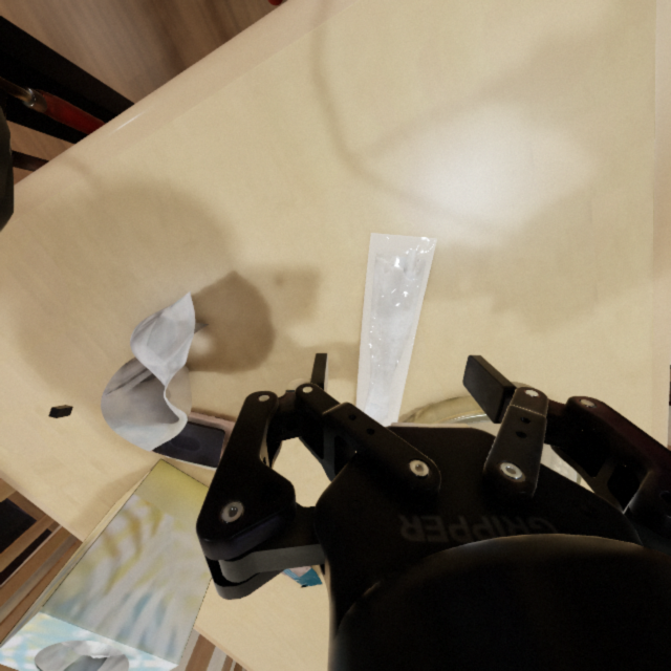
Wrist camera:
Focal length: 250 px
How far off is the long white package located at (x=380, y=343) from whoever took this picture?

21.8 cm

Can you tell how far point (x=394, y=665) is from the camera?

3.3 cm

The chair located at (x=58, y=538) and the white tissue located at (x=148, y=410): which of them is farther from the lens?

the chair

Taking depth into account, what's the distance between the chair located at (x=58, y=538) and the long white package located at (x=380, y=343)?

78.1 cm

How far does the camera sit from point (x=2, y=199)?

6.7 cm

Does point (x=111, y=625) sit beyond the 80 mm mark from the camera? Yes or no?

yes

